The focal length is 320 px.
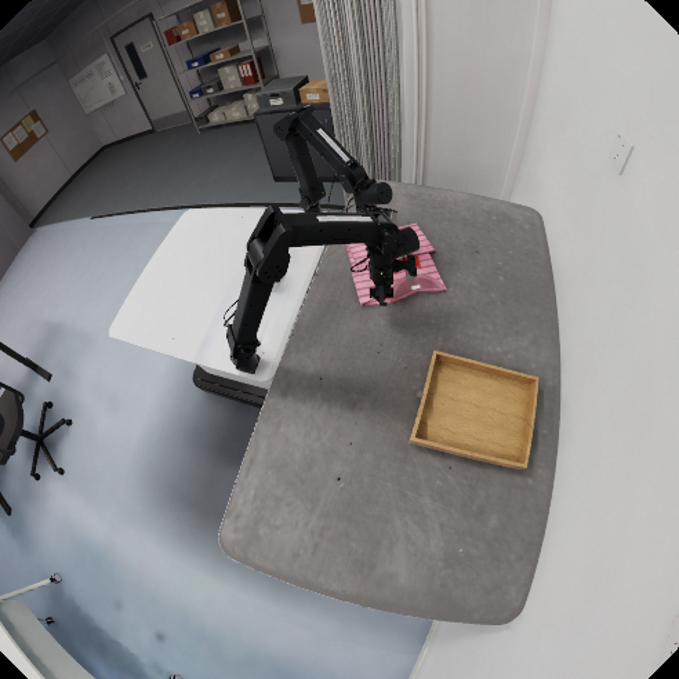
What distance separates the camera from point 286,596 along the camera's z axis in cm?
110.6

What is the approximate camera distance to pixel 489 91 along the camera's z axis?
105.1cm

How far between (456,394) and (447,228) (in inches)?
23.27

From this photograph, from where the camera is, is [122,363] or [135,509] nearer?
[135,509]

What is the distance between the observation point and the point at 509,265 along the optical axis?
903mm

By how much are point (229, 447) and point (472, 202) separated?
1582mm

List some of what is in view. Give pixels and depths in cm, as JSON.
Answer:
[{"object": "box", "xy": [472, 395], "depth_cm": 72.7}]

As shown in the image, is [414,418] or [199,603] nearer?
[414,418]

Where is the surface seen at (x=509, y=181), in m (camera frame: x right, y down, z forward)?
(0.963, -0.893, 1.451)

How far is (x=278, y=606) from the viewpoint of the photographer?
3.550 feet

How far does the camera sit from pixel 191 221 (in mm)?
1190

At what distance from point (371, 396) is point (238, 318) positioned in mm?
368

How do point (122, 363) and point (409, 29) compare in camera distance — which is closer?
point (409, 29)

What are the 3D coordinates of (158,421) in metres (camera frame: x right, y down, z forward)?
(-1.060, 0.479, 1.594)

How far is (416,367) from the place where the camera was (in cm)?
78.6

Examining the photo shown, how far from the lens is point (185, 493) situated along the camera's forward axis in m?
1.39

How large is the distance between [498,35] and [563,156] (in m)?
0.68

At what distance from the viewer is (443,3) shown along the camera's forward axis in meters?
0.73
